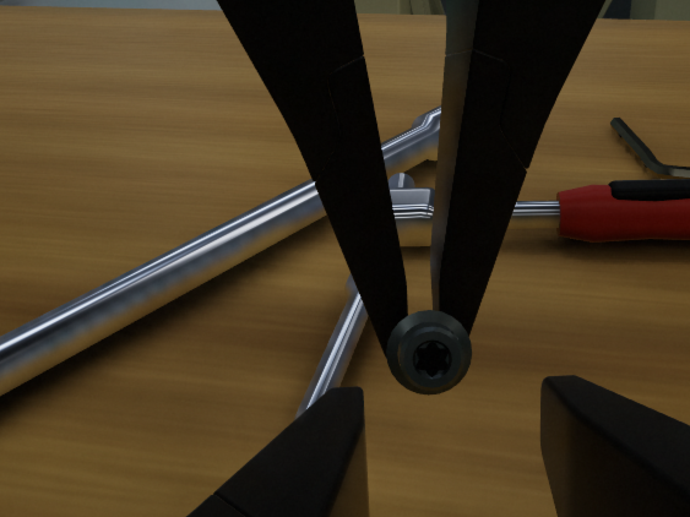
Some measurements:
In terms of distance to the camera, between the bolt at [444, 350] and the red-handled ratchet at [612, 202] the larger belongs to the red-handled ratchet.
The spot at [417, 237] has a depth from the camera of 31.0 cm.
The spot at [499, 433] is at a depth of 23.2 cm.
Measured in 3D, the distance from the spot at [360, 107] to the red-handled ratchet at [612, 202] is 20.0 cm.
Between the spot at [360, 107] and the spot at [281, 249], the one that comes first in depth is the spot at [360, 107].
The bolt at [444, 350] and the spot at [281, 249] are 19.8 cm apart.
